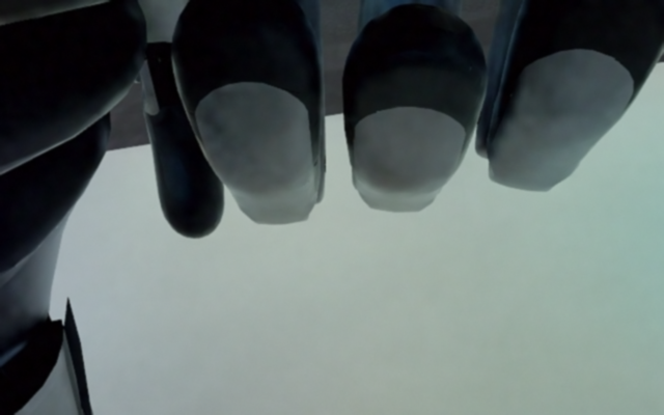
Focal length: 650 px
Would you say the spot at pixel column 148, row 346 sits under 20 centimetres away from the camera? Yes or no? No.
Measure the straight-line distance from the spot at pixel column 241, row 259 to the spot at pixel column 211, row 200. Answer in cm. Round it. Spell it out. Forty centimetres.
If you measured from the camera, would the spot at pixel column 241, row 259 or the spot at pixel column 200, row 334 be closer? The spot at pixel column 200, row 334.
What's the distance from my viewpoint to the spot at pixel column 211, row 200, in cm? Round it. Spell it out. Twelve centimetres.
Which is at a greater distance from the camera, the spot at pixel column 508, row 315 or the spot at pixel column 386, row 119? The spot at pixel column 508, row 315.
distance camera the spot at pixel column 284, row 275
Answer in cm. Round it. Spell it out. Forty-nine centimetres.
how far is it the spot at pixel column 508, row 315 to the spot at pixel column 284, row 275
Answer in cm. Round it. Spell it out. Seventeen centimetres.
